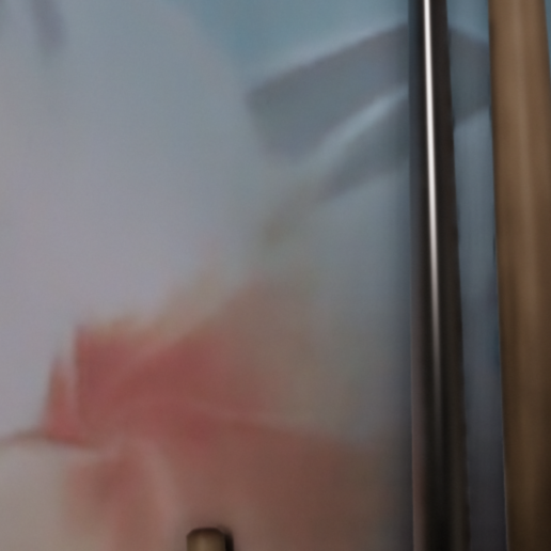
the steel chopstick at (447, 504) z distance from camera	12.2 centimeters
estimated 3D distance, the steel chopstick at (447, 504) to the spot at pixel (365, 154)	3.5 centimeters
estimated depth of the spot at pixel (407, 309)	12.7 centimeters
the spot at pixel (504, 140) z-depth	12.0 centimeters
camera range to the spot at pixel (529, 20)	11.8 centimeters
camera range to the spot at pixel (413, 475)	12.4 centimeters
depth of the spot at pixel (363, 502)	12.8 centimeters
